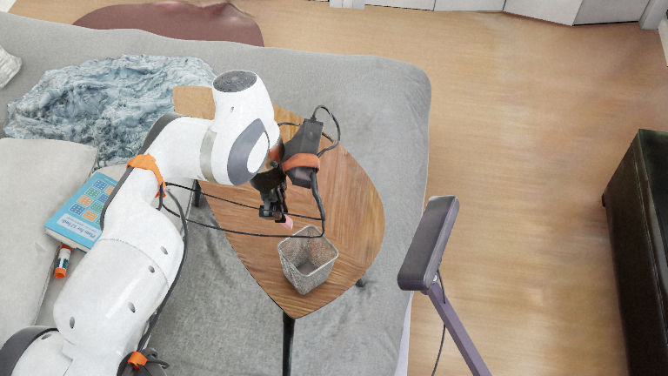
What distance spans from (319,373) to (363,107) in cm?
101.8

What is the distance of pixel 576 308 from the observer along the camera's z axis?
2452 millimetres

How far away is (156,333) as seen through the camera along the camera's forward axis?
177.7 cm

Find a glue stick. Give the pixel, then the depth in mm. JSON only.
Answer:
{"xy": [65, 254], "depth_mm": 1715}

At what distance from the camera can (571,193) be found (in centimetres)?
278.9

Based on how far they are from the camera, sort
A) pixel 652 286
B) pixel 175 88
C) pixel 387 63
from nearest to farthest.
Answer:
pixel 175 88, pixel 652 286, pixel 387 63

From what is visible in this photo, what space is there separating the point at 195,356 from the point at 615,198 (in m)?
1.814

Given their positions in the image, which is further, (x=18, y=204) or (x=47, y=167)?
(x=47, y=167)

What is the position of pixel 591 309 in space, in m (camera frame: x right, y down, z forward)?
(0.997, 0.469, 2.453)

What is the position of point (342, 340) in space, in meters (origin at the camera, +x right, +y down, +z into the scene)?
(0.024, 0.439, 1.825)

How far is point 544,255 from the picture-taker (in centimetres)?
259.2

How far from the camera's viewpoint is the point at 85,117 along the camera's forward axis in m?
2.217

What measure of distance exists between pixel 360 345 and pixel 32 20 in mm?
1919

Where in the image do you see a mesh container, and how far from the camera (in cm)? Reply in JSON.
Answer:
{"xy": [303, 271], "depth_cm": 137.6}

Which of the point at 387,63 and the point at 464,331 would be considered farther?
the point at 387,63

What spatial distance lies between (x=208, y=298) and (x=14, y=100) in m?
1.118

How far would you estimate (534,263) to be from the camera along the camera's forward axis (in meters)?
2.568

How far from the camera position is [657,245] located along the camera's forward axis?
2.164 m

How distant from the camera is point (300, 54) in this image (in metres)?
2.528
